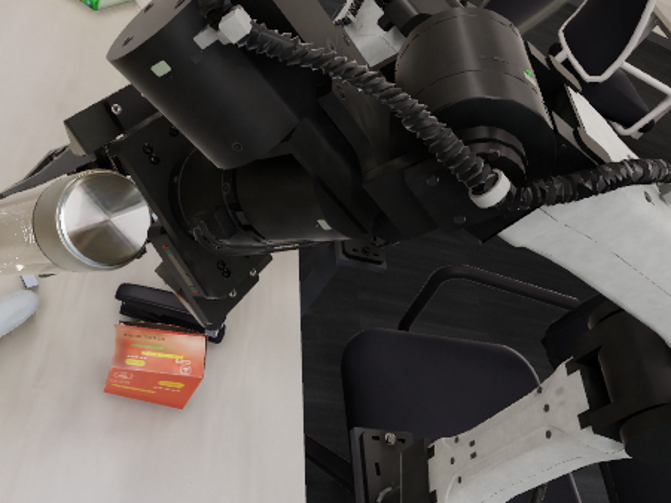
Input: Depth estimate for the red cardboard box at (148,371), please. I need it in cm.
Output: 56.1 centimetres
Input: dist pixel (542,435) to the red cardboard box at (148,371) (cm)?
Output: 36.5 centimetres
Input: How much distance separates the camera from pixel (81,457) (cm)?
Output: 56.4 centimetres
Input: How much extra distance from the camera does pixel (116,396) have compared with pixel (469,496) (cm)?
Output: 12.9 centimetres
Input: Need depth of pixel (131,389) from the camera. I need it in cm.
Output: 59.5 centimetres
Input: From the camera, how far is pixel (412,305) (cm)?
Output: 118.3 centimetres
